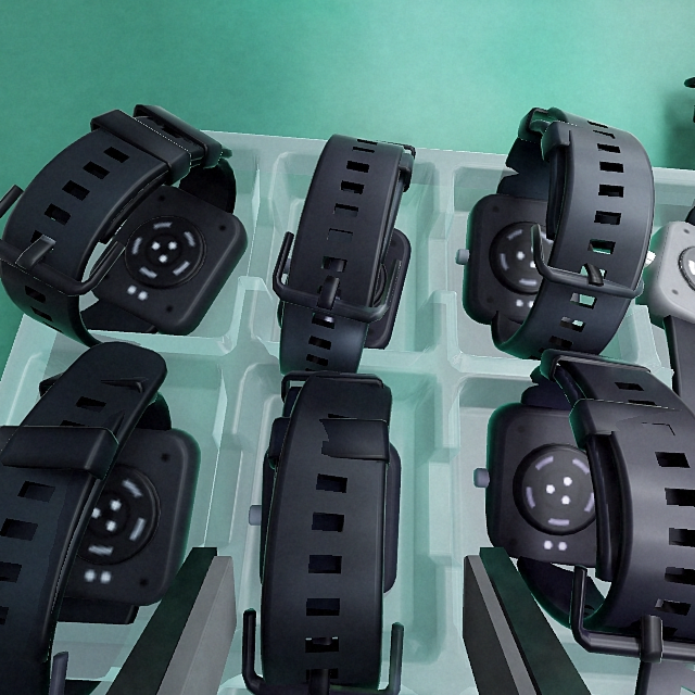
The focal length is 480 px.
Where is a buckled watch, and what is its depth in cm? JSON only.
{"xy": [350, 451], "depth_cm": 8.8}
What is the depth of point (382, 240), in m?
0.108
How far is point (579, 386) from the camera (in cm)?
10.4
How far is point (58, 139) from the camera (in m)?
0.181
